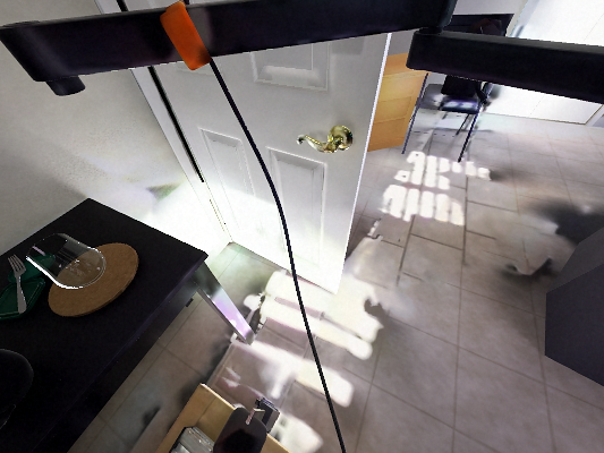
Which one is closer up, point [110, 31] or the round cork trivet at [76, 302]? -> Point [110, 31].
The metal utensil at [23, 302] or point [305, 14]: which one is farther away from the camera? -> The metal utensil at [23, 302].
Tell me the distance from the camera to the glass cup at [67, 273]. -> 413 millimetres.
From this vantage point, how far off is point [224, 5]? -> 122 millimetres.
From the camera's point of view, is point [23, 270] more than 1000 millimetres away? -> No.
